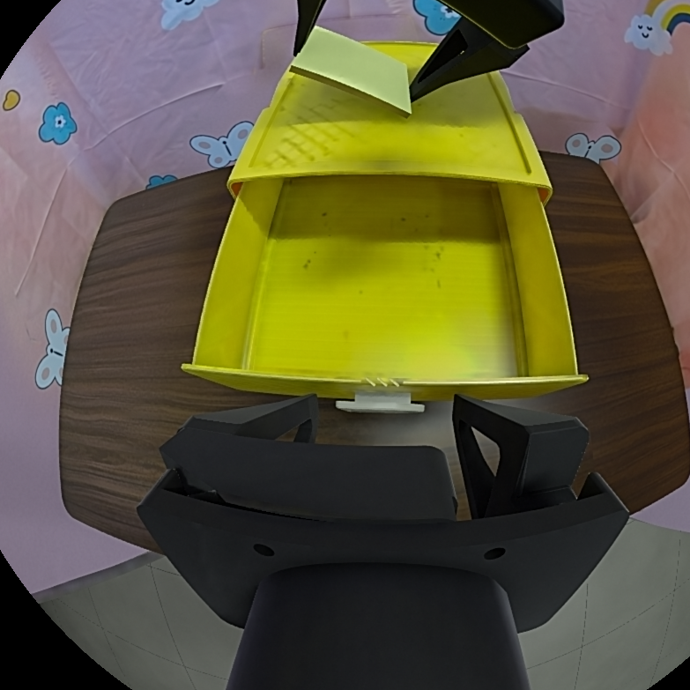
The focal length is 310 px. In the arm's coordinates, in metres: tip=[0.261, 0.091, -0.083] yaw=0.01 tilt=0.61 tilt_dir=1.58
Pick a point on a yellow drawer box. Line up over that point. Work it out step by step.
Yellow drawer box: pixel (327, 248)
Where the gripper would land: (385, 408)
Gap right in the image ≈ -0.041 m
Gap up in the image ≈ 0.107 m
Image right, in the arm's axes = (cos(yaw), sin(yaw)) = (cos(0.01), sin(0.01)) = (1.000, 0.010)
Image up, in the arm's axes = (-sin(yaw), cos(yaw)) = (-0.010, 1.000)
Move = gap right · image right + gap up · image up = -0.041 · (1.000, 0.010) + 0.107 · (-0.010, 1.000) = (-0.042, 0.107) m
New position = tip + move = (0.261, 0.091) + (-0.042, 0.107) = (0.219, 0.198) m
Distance to move = √((-0.042)² + 0.107²) = 0.115 m
Lined up before the move (within 0.02 m)? 0.115 ≥ 0.02, so no
